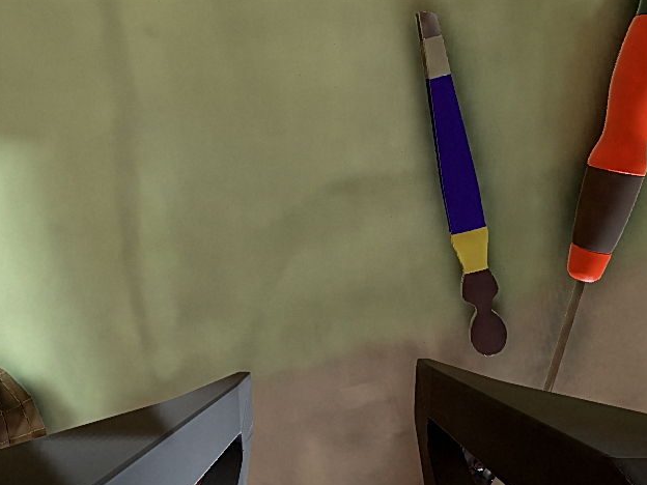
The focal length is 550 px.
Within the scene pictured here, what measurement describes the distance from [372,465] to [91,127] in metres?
0.14

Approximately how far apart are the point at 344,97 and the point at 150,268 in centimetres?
7.7

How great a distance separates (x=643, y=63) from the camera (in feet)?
0.45

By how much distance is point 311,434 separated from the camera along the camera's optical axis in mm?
183

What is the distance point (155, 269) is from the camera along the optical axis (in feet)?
0.55

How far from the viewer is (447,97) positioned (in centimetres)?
14.7

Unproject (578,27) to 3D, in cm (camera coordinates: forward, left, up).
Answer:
(14.9, -6.9, 5.8)

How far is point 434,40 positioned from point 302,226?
63 millimetres

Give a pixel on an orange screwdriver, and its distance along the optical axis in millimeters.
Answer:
(628, 161), 144 millimeters

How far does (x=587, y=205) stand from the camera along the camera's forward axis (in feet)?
0.50

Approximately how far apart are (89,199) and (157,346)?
5.0 centimetres

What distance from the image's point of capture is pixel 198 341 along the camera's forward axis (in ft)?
0.57

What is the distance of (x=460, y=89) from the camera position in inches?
6.05

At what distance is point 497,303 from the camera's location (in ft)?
0.56

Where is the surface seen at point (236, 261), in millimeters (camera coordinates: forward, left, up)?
(167, 26, -6)

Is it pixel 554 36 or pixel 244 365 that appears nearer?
pixel 554 36

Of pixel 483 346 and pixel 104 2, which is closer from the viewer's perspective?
pixel 104 2
